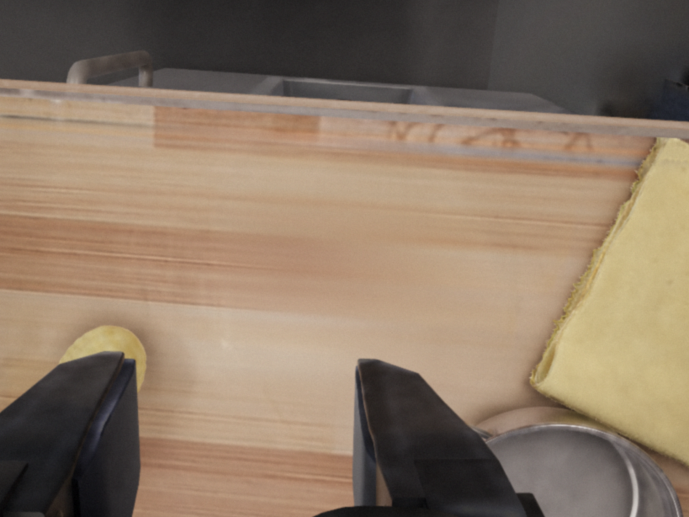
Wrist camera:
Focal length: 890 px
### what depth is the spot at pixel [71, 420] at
122 millimetres

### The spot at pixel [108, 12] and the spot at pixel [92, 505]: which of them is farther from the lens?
The spot at pixel [108, 12]

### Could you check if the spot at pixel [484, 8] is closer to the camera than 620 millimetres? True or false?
False

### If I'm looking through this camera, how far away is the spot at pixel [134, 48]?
844 millimetres

